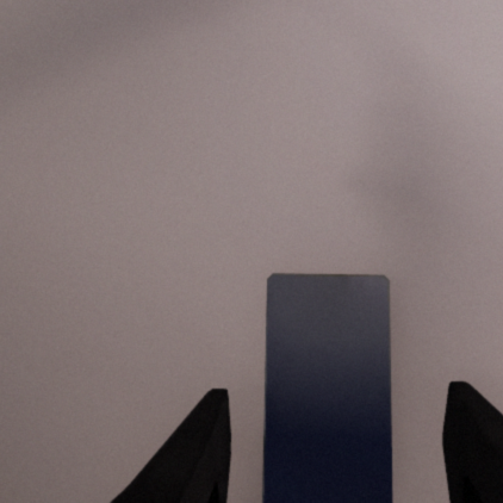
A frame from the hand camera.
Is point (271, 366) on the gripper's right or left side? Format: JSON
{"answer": "left"}
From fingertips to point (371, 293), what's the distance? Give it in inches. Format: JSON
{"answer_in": 0.8}
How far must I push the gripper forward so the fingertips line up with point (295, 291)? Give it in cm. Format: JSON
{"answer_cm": 1.2}
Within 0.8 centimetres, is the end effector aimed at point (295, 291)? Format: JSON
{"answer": false}
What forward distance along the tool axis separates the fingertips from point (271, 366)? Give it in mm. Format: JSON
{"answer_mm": 6}
